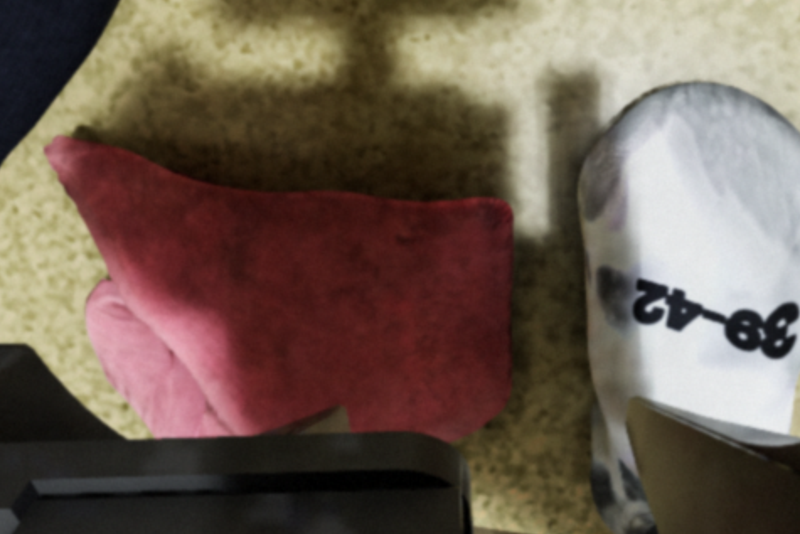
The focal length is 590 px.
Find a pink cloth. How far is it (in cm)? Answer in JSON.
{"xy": [305, 267], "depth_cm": 18.3}
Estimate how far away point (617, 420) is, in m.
0.191
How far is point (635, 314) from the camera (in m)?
0.186
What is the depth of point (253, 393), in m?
0.197
